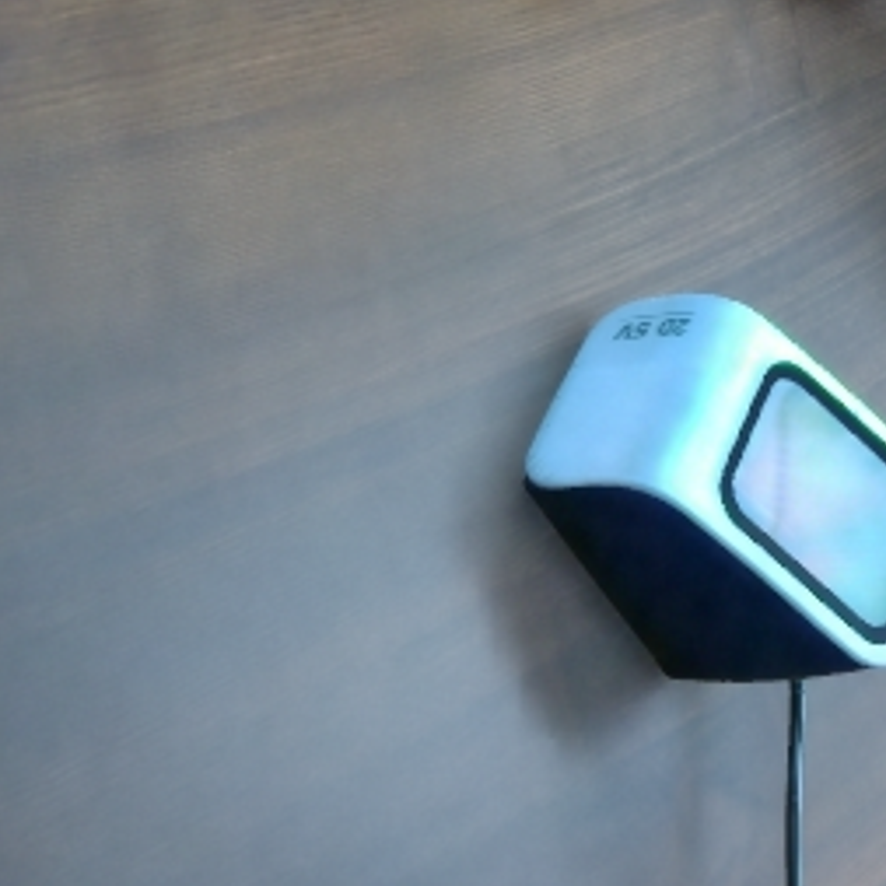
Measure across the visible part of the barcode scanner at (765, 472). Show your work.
Physical size ≈ 10.6 cm
Endpoints: (624, 623), (844, 389)
Apparent size = √((844 − 624)² + (623 − 389)²) = 321 px
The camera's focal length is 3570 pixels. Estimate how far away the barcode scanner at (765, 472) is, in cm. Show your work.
Depth = focal length × physical size ÷ apparent size = 3570 × 10.6 ÷ 321 = 117.9 cm
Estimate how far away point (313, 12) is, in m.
1.098
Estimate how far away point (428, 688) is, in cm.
108.8
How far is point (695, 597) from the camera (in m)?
1.149
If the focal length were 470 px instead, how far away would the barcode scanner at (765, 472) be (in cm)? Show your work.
Depth = focal length × physical size ÷ apparent size = 470 × 10.6 ÷ 321 = 15.5 cm
